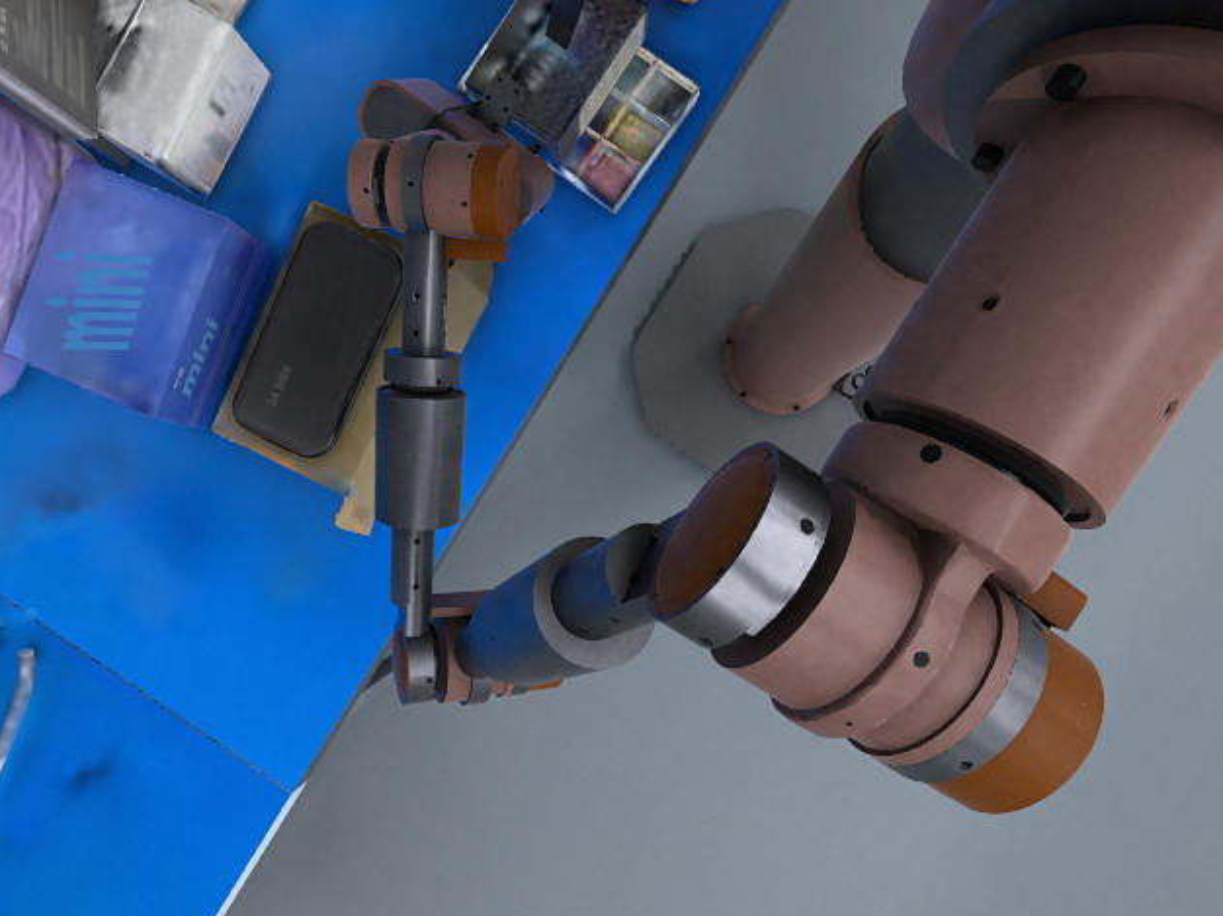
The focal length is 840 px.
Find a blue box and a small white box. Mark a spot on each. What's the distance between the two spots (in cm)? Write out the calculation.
Blue box: pixel (167, 348), depth ≈ 77.6 cm
Small white box: pixel (168, 53), depth ≈ 77.5 cm
Gap in the image plane ≈ 27.0 cm
Depth gap = 77.6 - 77.5 = 0.1 cm
Total distance = √(gap in the image plane² + depth gap²) = √(27.0² + 0.1²) = 27.0 cm
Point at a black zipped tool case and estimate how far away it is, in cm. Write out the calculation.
Position in the image: (362, 295)
Opposite edges: (275, 445), (365, 236)
Apparent size = √((365 - 275)² + (445 - 236)²) = 228 px
Actual size ≈ 20.9 cm
Distance = focal length × actual size / apparent size = 840 × 20.9 / 228 = 77.0 cm
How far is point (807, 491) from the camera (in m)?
0.28
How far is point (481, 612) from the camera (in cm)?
49.6
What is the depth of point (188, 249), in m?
0.77
